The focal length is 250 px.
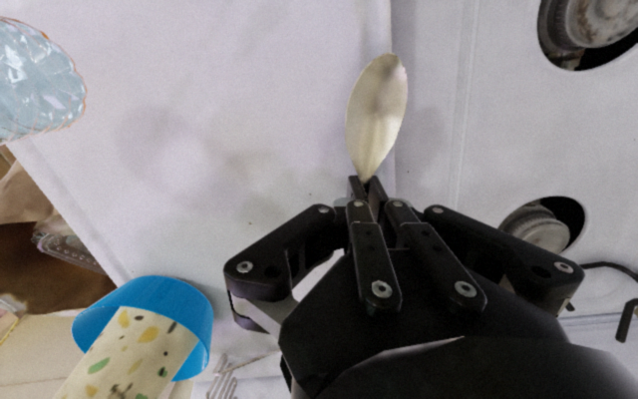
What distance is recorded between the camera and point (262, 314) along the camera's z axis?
0.08 metres

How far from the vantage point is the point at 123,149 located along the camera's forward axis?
18.8cm

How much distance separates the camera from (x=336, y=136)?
18.2 cm

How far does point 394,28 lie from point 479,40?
0.08 m

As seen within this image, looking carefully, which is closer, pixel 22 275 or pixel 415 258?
pixel 415 258

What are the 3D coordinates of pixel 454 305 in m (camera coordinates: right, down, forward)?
(0.039, 0.030, 0.072)

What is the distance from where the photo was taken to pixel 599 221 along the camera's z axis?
29.5cm

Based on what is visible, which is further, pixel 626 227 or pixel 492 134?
pixel 626 227

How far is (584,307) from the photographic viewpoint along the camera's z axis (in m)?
0.34

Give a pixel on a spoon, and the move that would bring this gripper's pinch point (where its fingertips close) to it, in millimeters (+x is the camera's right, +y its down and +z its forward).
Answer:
(376,120), offset (5, -39, -23)

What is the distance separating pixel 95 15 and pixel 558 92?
358 mm

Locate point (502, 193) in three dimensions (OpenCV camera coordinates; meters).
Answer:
(0.203, -0.007, 0.279)

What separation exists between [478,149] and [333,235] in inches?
8.48

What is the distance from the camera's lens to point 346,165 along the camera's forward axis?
0.19 metres

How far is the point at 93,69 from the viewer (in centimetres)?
16.3

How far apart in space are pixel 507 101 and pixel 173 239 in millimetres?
331

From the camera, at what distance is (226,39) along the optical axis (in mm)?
154

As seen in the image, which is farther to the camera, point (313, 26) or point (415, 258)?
point (313, 26)
